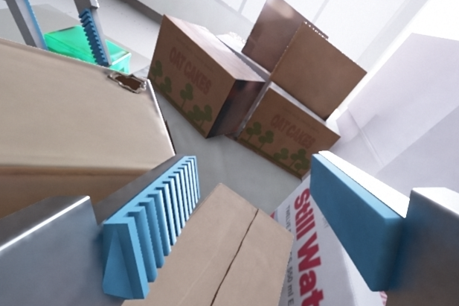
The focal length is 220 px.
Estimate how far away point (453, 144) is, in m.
0.265
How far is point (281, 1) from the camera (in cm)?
56.5
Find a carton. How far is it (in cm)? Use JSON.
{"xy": [208, 91], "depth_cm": 49.7}
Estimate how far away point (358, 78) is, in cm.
51.8
